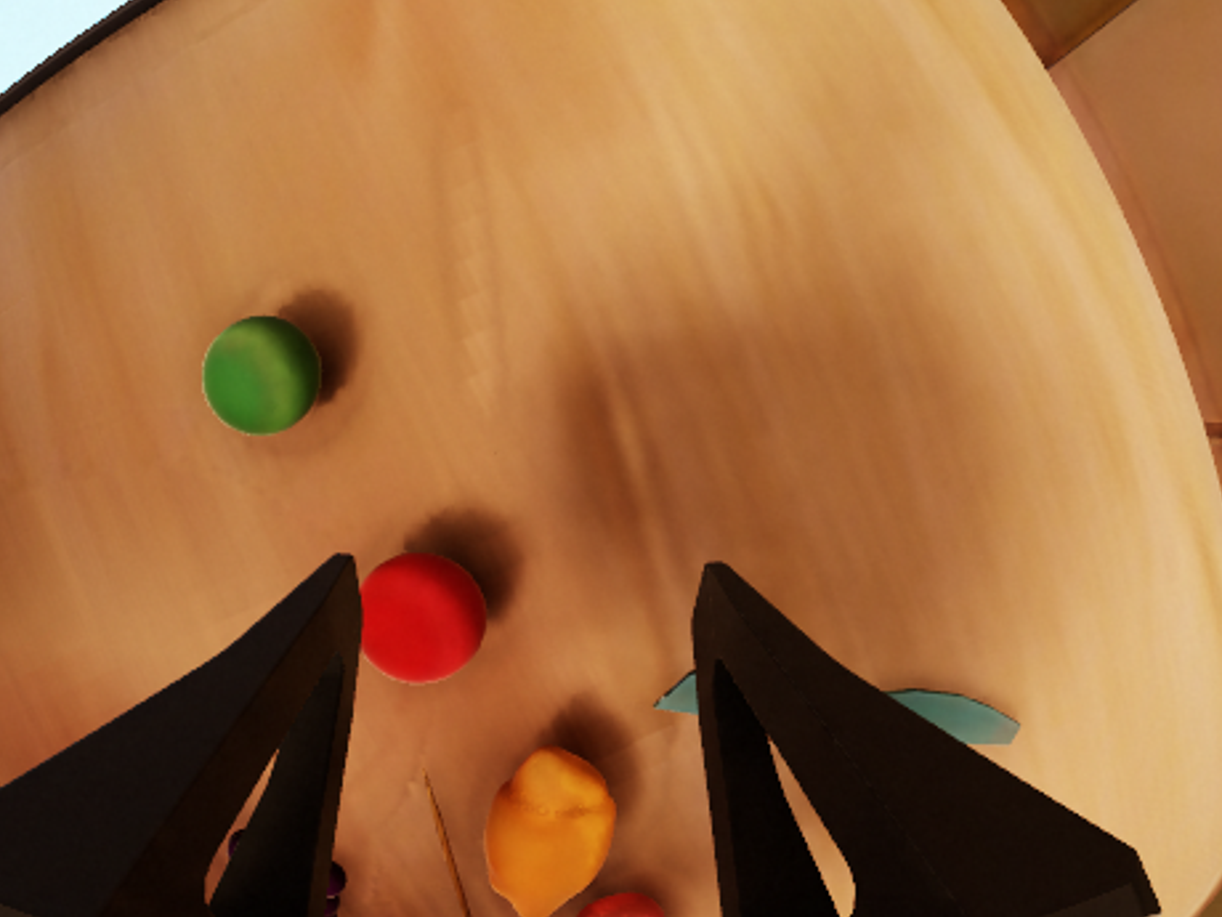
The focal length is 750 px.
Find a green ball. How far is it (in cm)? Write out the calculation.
Pixel: (282, 370)
Opposite edges: (261, 316), (261, 435)
Size in pixels = 435 - 316 = 119 px
True size ≈ 2.6 cm
Depth = focal length × true size / size in pixels = 750 × 2.6 / 119 = 16.4 cm
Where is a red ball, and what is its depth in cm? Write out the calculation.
Pixel: (407, 591)
Opposite edges: (422, 552), (422, 683)
Size in pixels = 683 - 552 = 131 px
True size ≈ 2.8 cm
Depth = focal length × true size / size in pixels = 750 × 2.8 / 131 = 16.0 cm
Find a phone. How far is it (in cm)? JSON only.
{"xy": [11, 33], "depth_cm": 17.8}
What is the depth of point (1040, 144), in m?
0.178
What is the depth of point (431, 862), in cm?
17.0
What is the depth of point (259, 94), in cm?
18.3
